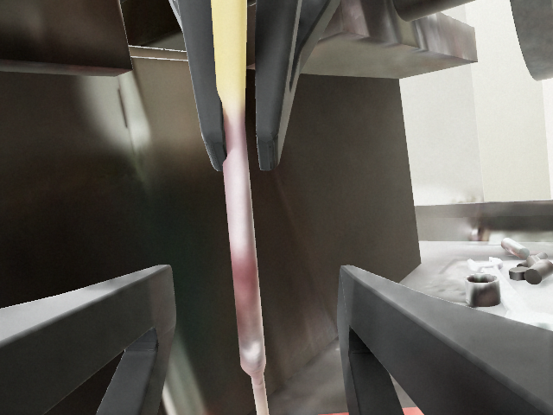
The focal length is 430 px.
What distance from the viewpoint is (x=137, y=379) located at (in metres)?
0.077

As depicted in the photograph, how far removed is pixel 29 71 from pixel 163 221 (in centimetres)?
8.6

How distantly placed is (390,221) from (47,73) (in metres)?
0.327

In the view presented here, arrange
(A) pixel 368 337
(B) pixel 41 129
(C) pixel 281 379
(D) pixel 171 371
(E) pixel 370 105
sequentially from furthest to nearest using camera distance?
(E) pixel 370 105 → (C) pixel 281 379 → (D) pixel 171 371 → (B) pixel 41 129 → (A) pixel 368 337

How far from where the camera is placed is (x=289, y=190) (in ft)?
0.977

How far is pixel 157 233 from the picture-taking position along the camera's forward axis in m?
0.213

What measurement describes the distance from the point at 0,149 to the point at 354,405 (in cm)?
15.4

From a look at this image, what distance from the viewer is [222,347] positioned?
0.243 metres

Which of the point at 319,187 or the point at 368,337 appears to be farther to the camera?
the point at 319,187

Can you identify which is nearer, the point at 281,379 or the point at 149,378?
the point at 149,378

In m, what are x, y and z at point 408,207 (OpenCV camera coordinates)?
(0.139, 0.000, 0.459)

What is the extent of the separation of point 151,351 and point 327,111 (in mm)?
286

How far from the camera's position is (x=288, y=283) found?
0.960ft

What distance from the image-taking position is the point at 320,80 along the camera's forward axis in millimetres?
335

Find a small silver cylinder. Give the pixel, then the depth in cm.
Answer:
(506, 243), 47.8 cm

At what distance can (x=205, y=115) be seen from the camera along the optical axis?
7.3 cm

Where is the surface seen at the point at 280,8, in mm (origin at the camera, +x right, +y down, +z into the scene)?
(1, -33, 72)

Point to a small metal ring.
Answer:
(486, 295)

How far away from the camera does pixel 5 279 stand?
16.0 centimetres
